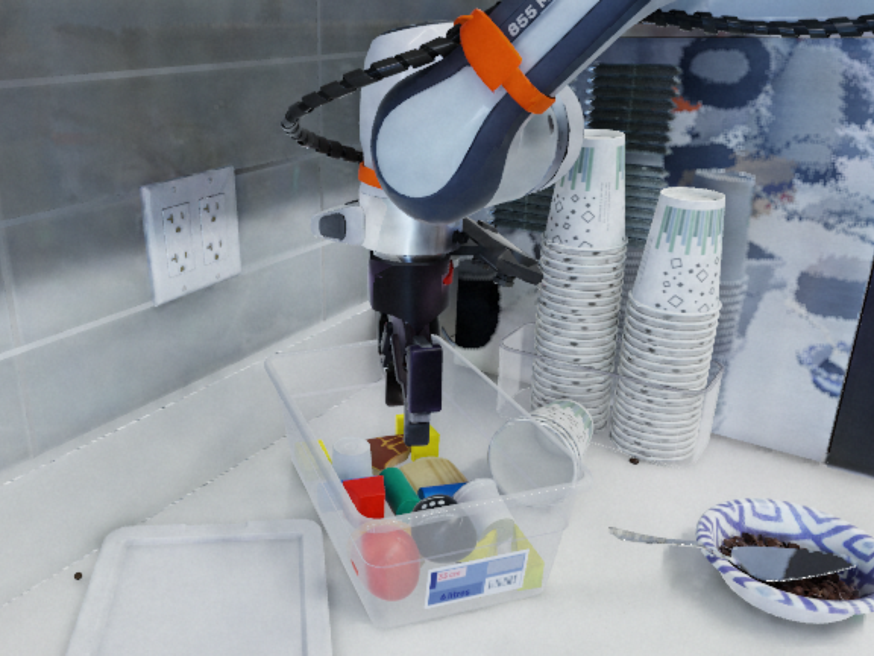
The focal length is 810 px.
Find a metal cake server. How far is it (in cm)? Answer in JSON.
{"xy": [744, 558], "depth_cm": 67.7}
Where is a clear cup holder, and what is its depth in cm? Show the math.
Pixel: (675, 450)
Edges: (499, 370), (712, 418)
Span in pixels = √((712 − 499)² + (418 − 370)²) = 218 px
True span ≈ 23.1 cm
Distance = focal length × true span / span in pixels = 810 × 23.1 / 218 = 85.8 cm
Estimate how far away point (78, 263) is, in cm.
69.2
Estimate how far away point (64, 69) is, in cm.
64.3
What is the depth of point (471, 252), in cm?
68.7
